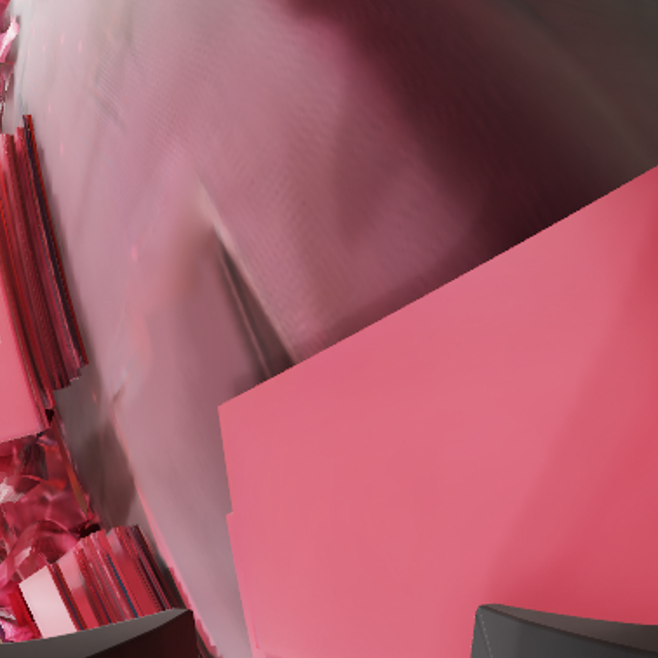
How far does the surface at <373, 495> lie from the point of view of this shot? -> 9.2 cm.
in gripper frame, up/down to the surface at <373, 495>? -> 1.7 cm up.
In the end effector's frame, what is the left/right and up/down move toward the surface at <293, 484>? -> 0.7 cm left, 1.2 cm up.
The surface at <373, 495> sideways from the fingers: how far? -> 0.7 cm right.
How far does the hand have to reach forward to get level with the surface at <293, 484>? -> 4.4 cm.
